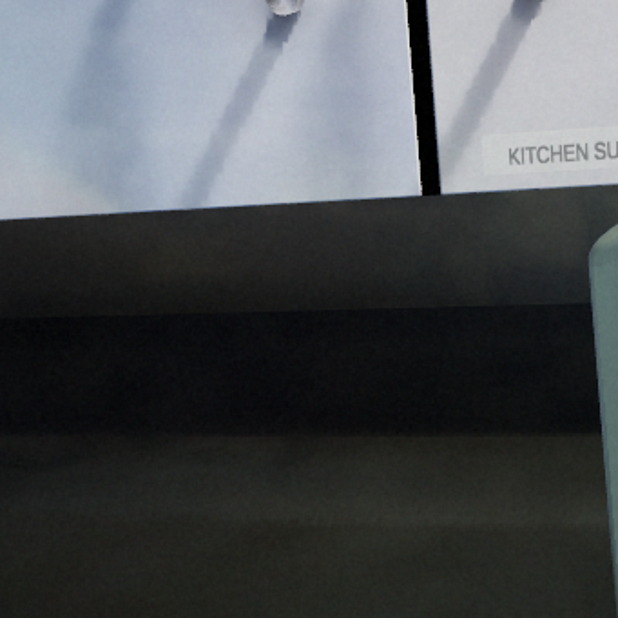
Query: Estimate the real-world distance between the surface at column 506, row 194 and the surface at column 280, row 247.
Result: Best guess: 14.6cm.
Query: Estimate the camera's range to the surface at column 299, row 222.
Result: I'd estimate 82.1cm.
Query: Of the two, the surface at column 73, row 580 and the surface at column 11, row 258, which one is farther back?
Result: the surface at column 11, row 258
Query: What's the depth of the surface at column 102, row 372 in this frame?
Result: Approximately 66.1cm.
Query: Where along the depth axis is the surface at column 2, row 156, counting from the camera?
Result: The camera is 49.3cm from the surface at column 2, row 156.
